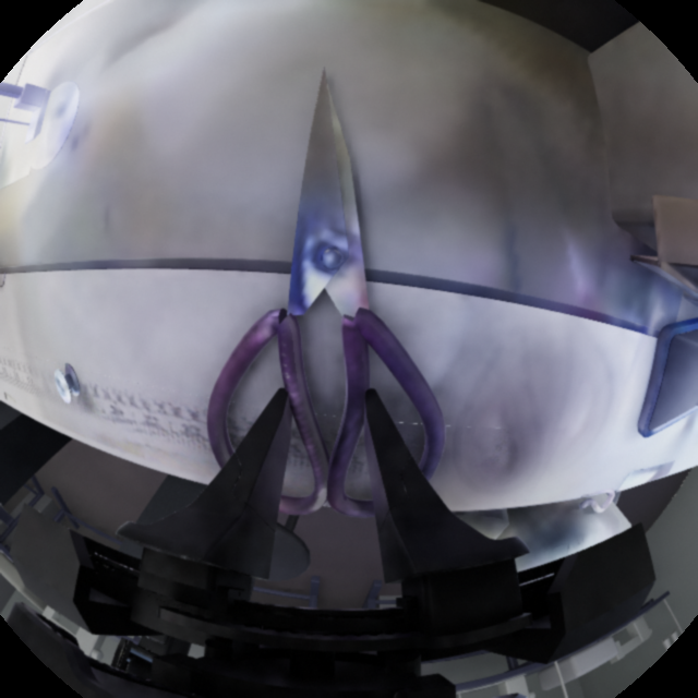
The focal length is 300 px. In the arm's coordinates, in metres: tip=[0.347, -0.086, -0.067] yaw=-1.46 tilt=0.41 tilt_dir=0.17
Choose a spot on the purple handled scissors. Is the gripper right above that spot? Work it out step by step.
Purple handled scissors: at (323, 250)
Going straight down, the gripper lands at: (325, 392)
Error right in the image ≈ 0.001 m
Error up in the image ≈ 0.056 m
Image right, in the arm's axes = (cos(yaw), sin(yaw)) = (cos(-1.46), sin(-1.46)) = (0.111, -0.994)
Image up, in the arm's axes = (-sin(yaw), cos(yaw)) = (0.994, 0.111)
Move = error right × image right + error up × image up = 0.001 × (0.111, -0.994) + 0.056 × (0.994, 0.111) = (0.056, 0.005) m
New position = tip + move = (0.347, -0.086) + (0.056, 0.005) = (0.403, -0.081) m
Length of the move = √(0.056² + 0.005²) = 0.056 m
Lined up (within 0.02 m)? 0.056 ≥ 0.02, so no
